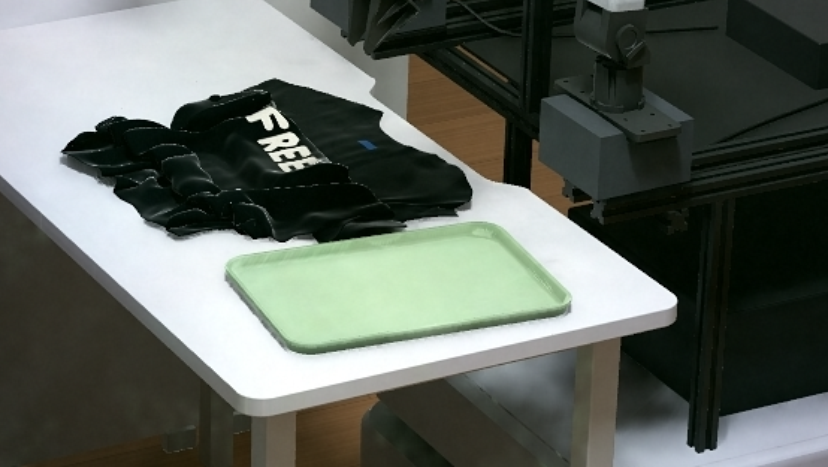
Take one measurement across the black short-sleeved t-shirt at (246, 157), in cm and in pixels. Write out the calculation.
Physical span ≈ 52.4 cm
Edge pixels: (64, 147), (463, 171)
Apparent span = sqrt((463 - 64)^2 + (171 - 147)^2) = 400 px
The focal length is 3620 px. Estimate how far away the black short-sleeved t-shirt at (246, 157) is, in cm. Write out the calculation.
Depth = focal length * physical span / apparent span = 3620 * 52.4 / 400 = 474.2 cm
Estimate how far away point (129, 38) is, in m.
5.15
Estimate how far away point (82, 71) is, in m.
5.03
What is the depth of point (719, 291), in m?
4.82
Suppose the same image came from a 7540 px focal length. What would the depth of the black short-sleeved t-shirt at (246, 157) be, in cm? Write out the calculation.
Depth = focal length * physical span / apparent span = 7540 * 52.4 / 400 = 987.7 cm
